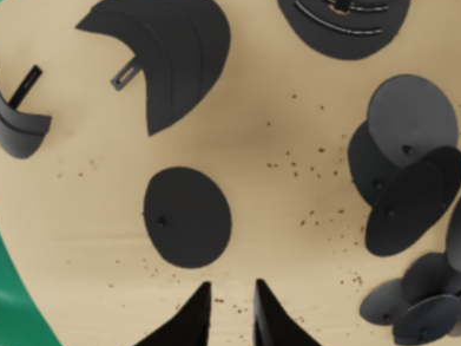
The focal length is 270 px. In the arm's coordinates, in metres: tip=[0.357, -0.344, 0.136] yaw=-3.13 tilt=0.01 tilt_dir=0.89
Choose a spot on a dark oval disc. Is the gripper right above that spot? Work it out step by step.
Dark oval disc: pixel (397, 217)
Where the gripper would land: (237, 222)
Offset right in the picture ≈ 0.102 m
Offset up in the picture ≈ 0.012 m
Picture right, in the arm's axes = (cos(yaw), sin(yaw)) = (cos(-3.13), sin(-3.13)) = (-1.000, -0.012)
Picture up, in the arm's axes = (-sin(yaw), cos(yaw)) = (0.012, -1.000)
Move = offset right · picture right + offset up · picture up = 0.102 · (-1.000, -0.012) + 0.012 · (0.012, -1.000) = (-0.102, -0.013) m
New position = tip + move = (0.357, -0.344) + (-0.102, -0.013) = (0.255, -0.357) m
Length of the move = √((-0.102)² + (-0.013)²) = 0.103 m
Lined up (within 0.02 m)? 0.103 ≥ 0.02, so no
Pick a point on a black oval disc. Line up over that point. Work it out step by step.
Black oval disc: pixel (448, 157)
Where the gripper would land: (237, 222)
Offset right in the picture ≈ 0.129 m
Offset up in the picture ≈ 0.057 m
Picture right, in the arm's axes = (cos(yaw), sin(yaw)) = (cos(-3.13), sin(-3.13)) = (-1.000, -0.012)
Picture up, in the arm's axes = (-sin(yaw), cos(yaw)) = (0.012, -1.000)
Move = offset right · picture right + offset up · picture up = 0.129 · (-1.000, -0.012) + 0.057 · (0.012, -1.000) = (-0.128, -0.059) m
New position = tip + move = (0.357, -0.344) + (-0.128, -0.059) = (0.229, -0.403) m
Length of the move = √((-0.128)² + (-0.059)²) = 0.141 m
Lined up before moving (within 0.02 m)? 0.141 ≥ 0.02, so no
